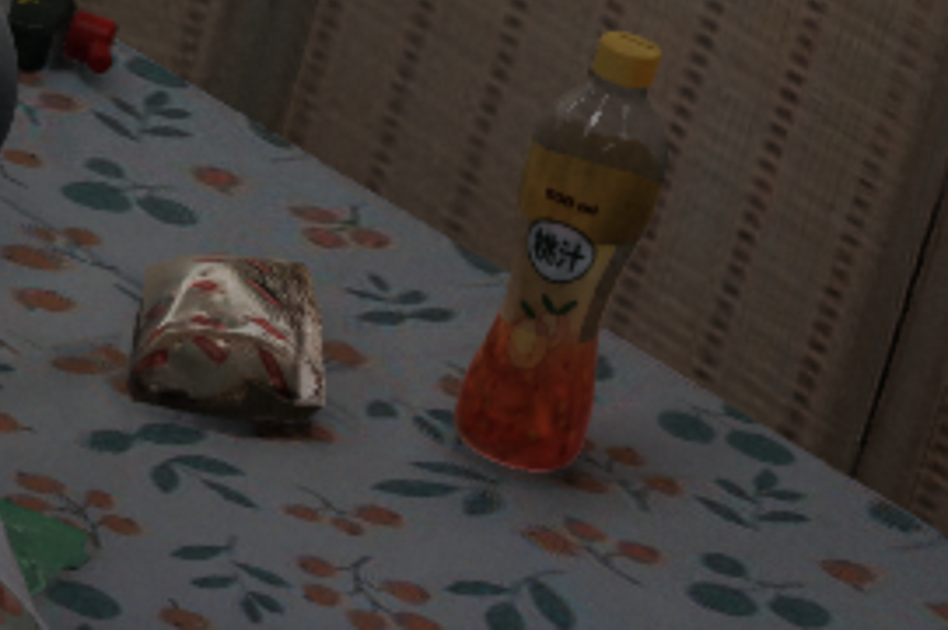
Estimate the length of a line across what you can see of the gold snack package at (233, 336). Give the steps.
Real size ≈ 9.4 cm
Edge pixels: (133, 331), (321, 342)
Apparent size = √((321 − 133)² + (342 − 331)²) = 188 px
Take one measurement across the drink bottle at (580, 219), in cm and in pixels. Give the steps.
Real size ≈ 19.8 cm
Edge pixels: (510, 464), (619, 84)
Apparent size = √((619 − 510)² + (464 − 84)²) = 395 px
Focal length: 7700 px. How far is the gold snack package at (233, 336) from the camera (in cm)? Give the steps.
Distance = focal length × real size / apparent size = 7700 × 9.4 / 188 = 385.0 cm
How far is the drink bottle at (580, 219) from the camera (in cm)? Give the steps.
Distance = focal length × real size / apparent size = 7700 × 19.8 / 395 = 386.0 cm
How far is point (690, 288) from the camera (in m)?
4.178
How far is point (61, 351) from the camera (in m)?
3.755
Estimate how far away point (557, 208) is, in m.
3.698
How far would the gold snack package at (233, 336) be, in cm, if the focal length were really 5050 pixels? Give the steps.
Distance = focal length × real size / apparent size = 5050 × 9.4 / 188 = 252.5 cm
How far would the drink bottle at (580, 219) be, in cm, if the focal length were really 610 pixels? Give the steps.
Distance = focal length × real size / apparent size = 610 × 19.8 / 395 = 30.6 cm
